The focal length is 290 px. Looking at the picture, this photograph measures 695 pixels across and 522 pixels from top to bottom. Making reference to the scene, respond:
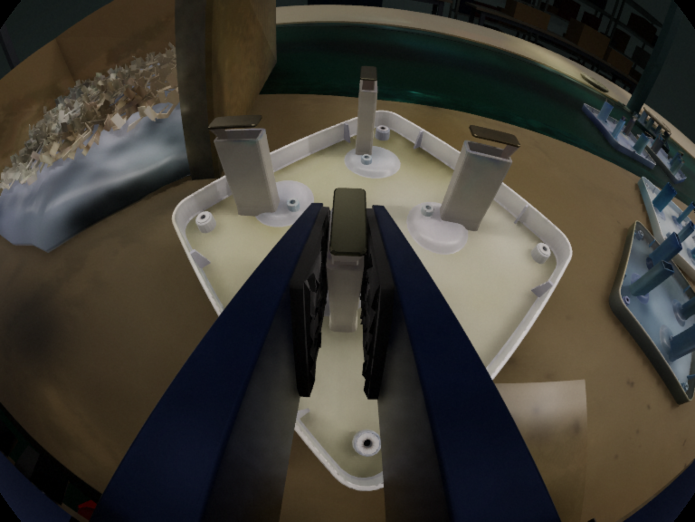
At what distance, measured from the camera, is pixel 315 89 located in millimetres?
309

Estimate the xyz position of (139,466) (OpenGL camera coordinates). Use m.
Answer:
(-0.014, -0.014, -0.013)

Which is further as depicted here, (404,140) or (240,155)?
(404,140)

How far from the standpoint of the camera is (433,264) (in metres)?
0.118

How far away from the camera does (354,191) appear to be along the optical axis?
70 millimetres

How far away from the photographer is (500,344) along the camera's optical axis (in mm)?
98

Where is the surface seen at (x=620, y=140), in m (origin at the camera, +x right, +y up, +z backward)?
(0.516, 0.227, -0.334)

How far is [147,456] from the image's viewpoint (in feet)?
0.044

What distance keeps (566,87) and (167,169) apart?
803 millimetres

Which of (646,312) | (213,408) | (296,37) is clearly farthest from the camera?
(296,37)

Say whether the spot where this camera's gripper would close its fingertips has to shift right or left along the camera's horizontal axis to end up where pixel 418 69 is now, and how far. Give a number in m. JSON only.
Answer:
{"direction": "right", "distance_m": 0.114}

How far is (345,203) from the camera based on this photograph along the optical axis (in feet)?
0.222

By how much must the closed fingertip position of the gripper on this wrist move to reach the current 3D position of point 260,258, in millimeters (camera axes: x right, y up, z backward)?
(-36, -4, -26)

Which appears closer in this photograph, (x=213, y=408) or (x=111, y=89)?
(x=213, y=408)

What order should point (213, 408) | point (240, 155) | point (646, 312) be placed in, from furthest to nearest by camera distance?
1. point (646, 312)
2. point (240, 155)
3. point (213, 408)

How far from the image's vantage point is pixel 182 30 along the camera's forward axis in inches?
4.78

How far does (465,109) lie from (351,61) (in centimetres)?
21.2

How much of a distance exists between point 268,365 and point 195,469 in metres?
0.016

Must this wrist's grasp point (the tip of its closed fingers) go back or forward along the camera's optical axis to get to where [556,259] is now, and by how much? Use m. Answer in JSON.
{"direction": "forward", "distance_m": 0.029}

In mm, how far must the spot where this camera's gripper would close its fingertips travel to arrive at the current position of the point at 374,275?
44

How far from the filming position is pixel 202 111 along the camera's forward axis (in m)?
0.170

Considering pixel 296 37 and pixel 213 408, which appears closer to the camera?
pixel 213 408

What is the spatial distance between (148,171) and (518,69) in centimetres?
71.3

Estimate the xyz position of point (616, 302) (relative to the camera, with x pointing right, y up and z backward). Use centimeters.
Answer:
(20.5, -3.1, -14.9)

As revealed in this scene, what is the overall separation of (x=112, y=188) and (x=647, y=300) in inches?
19.02

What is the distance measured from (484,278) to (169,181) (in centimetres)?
24.2

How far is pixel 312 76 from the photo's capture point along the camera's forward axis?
0.345 meters
